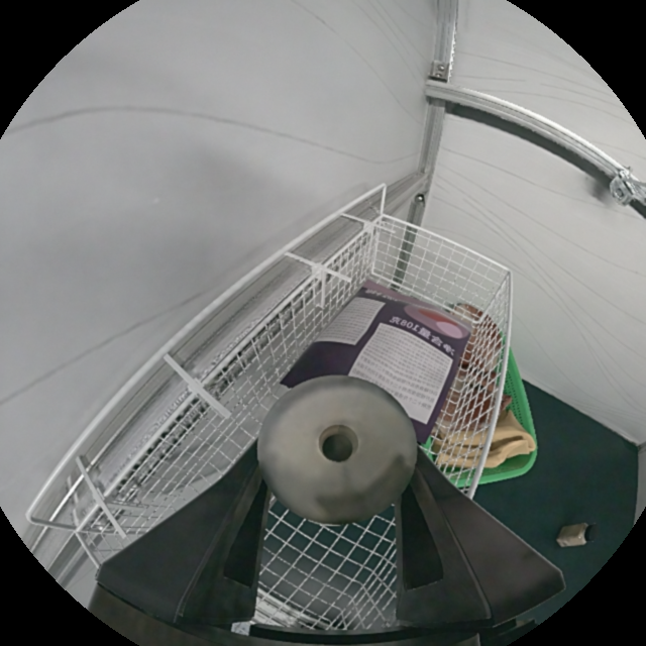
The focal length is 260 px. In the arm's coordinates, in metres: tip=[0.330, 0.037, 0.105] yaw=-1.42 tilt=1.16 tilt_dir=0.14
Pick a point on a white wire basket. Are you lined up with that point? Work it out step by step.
White wire basket: pixel (218, 409)
Going straight down, the gripper lands at: (328, 471)
Gap right in the image ≈ -0.055 m
Gap up in the image ≈ 0.014 m
Image right, in the arm's axes = (cos(yaw), sin(yaw)) = (cos(-1.42), sin(-1.42)) = (0.150, -0.989)
Image up, in the arm's axes = (-sin(yaw), cos(yaw)) = (0.989, 0.150)
Move = gap right * image right + gap up * image up = -0.055 * (0.150, -0.989) + 0.014 * (0.989, 0.150) = (0.006, 0.056) m
Target = tip + move = (0.330, 0.037) + (0.006, 0.056) = (0.336, 0.093) m
Distance to move = sqrt(0.006^2 + 0.056^2) = 0.056 m
Lined up (within 0.02 m)? 0.056 >= 0.02, so no
